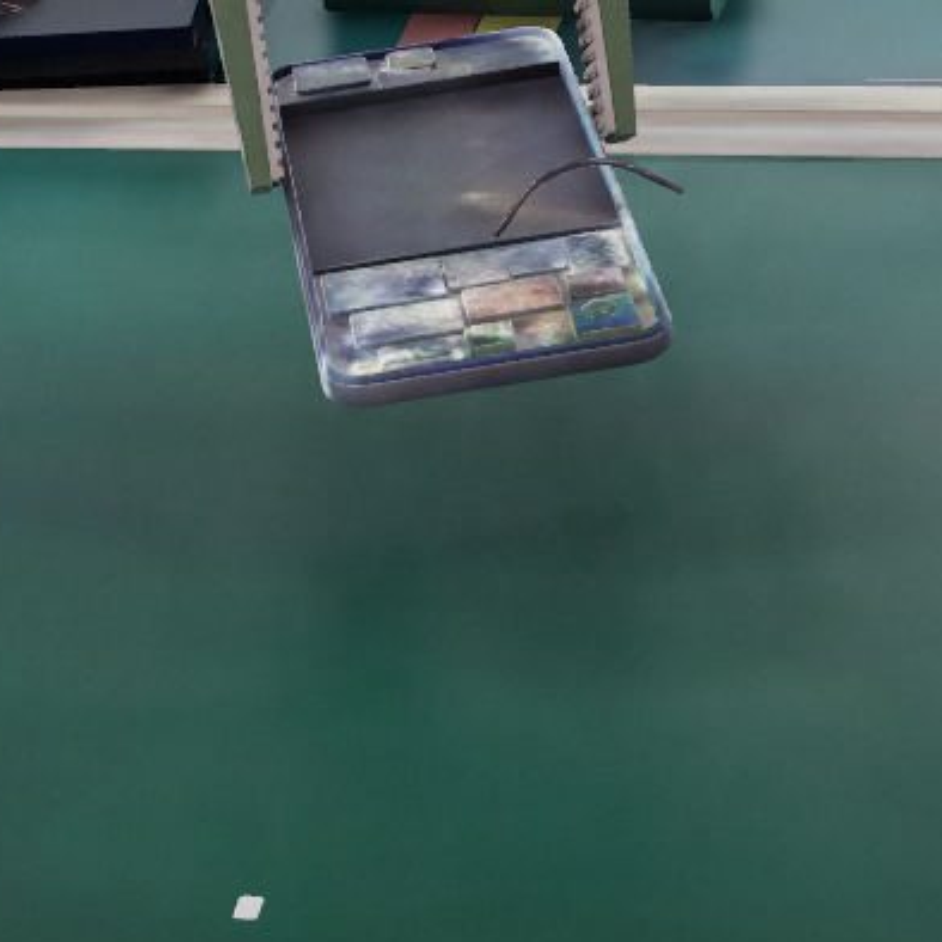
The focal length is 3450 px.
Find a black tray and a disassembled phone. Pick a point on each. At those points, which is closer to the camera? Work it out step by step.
Black tray: pixel (94, 29), depth ~ 100.6 cm
Disassembled phone: pixel (402, 209), depth ~ 80.1 cm
Depths: 80.1 < 100.6
Closer: disassembled phone
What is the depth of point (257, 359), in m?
0.882
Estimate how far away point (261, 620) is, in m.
0.782
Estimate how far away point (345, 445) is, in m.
0.841
